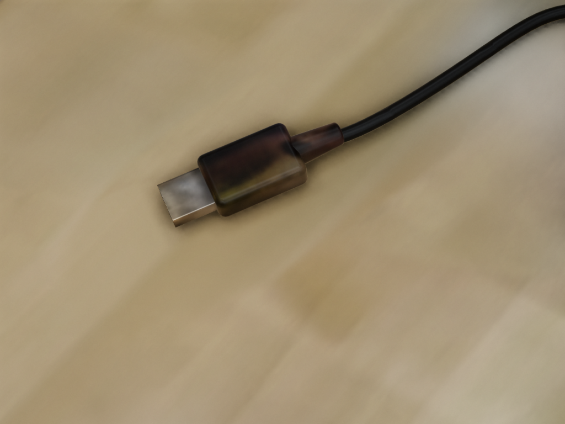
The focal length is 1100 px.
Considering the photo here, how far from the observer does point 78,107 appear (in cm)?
31.3

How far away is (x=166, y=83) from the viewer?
314 mm

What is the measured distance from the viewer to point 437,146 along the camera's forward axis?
0.30m

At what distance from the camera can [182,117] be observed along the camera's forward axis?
12.15 inches

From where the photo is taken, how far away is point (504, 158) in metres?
0.29

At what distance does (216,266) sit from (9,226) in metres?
0.06

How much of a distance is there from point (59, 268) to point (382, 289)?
0.280ft

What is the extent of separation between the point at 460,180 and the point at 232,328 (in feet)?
0.24

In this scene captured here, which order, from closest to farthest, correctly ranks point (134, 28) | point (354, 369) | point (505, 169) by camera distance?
point (354, 369), point (505, 169), point (134, 28)

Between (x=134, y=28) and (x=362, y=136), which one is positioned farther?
(x=134, y=28)

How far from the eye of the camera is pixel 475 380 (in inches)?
10.61

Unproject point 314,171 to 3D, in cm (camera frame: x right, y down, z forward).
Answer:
(0.9, -1.1, 29.8)

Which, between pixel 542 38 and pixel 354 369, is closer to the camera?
pixel 354 369

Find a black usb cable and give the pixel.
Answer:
(233, 178)

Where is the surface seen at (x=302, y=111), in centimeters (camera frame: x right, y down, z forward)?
(0.6, -2.8, 30.6)

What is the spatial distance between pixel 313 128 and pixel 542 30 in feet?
0.24

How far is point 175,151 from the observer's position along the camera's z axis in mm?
304

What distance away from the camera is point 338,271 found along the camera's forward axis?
28.5cm
